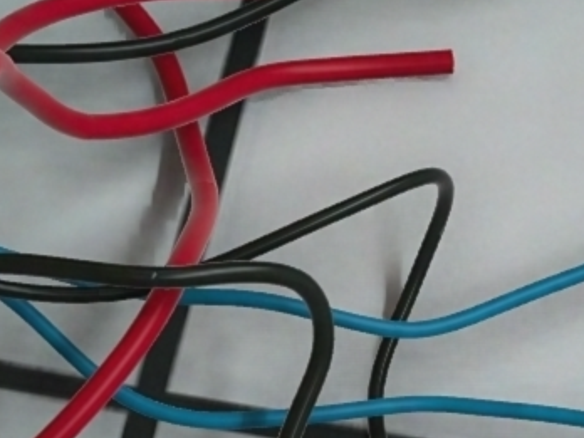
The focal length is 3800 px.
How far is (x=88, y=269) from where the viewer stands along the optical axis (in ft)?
1.373

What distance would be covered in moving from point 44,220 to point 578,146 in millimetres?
67

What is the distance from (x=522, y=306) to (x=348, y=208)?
3.4 cm

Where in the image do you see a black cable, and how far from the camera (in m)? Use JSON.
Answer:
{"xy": [406, 183], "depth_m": 0.442}

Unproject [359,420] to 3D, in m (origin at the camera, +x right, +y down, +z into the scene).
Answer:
(0.008, 0.024, 0.452)

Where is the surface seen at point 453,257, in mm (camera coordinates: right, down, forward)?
(20, 5, 466)

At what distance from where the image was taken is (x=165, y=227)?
1.534 feet

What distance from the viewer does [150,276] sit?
41.8cm

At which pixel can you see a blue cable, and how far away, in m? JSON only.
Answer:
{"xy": [547, 411], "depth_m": 0.443}

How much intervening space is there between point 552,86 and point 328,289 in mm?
42

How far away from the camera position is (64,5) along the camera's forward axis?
445 millimetres

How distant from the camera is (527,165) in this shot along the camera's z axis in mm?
474

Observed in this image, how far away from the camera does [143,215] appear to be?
0.469 m

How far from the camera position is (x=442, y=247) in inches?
18.36

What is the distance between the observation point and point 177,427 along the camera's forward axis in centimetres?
45.1
